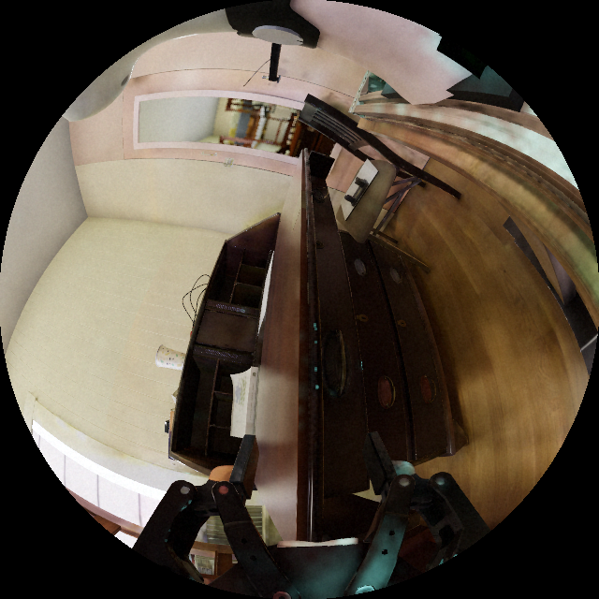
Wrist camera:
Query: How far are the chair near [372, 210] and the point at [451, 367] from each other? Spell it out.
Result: Seven hundred fifty-nine millimetres.
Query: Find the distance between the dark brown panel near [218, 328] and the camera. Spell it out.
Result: Seven hundred forty-eight millimetres.
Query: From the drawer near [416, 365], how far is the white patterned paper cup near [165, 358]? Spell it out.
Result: Eight hundred seventy-three millimetres.
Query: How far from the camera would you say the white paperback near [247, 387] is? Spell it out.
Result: Five hundred eighteen millimetres.
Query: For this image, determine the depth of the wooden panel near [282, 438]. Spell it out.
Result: One hundred seventy-eight millimetres.
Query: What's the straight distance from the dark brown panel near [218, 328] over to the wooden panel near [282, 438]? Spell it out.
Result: Six hundred forty-two millimetres.
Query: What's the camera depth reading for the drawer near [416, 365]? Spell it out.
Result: Six hundred eight millimetres.
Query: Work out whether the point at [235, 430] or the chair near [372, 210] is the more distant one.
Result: The chair near [372, 210].
